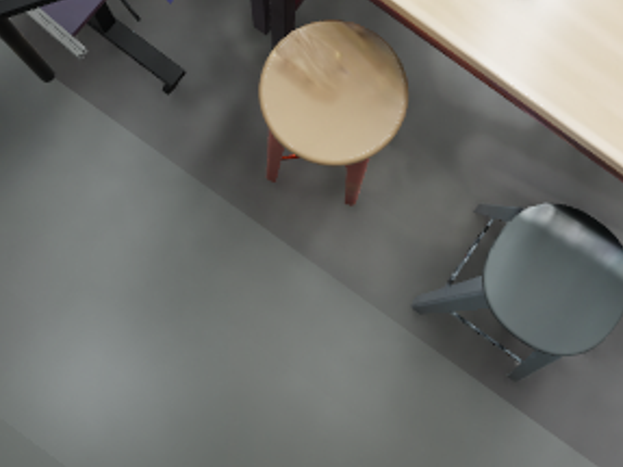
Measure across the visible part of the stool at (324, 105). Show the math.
True size: about 33.0 cm
Opposite edges: (258, 85), (398, 128)
Apparent size = sqrt((398 - 258)^2 + (128 - 85)^2) = 146 px
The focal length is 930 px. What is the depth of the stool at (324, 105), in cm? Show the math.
Distance from the camera = focal length * true size / apparent size = 930 * 33.0 / 146 = 210.2 cm
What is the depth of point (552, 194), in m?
2.78
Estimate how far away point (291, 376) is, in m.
2.60
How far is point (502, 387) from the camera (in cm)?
265.0
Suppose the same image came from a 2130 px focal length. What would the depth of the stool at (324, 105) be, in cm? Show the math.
Distance from the camera = focal length * true size / apparent size = 2130 * 33.0 / 146 = 481.4 cm
